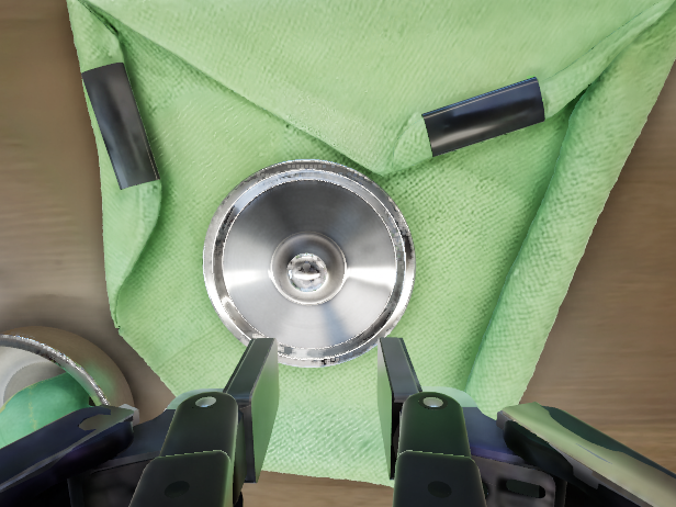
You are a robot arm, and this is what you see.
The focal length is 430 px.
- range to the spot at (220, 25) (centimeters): 17.9
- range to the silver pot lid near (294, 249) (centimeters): 19.6
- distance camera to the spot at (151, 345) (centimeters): 21.2
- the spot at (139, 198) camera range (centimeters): 19.0
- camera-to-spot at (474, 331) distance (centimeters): 20.7
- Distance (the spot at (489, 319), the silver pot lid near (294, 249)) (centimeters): 9.9
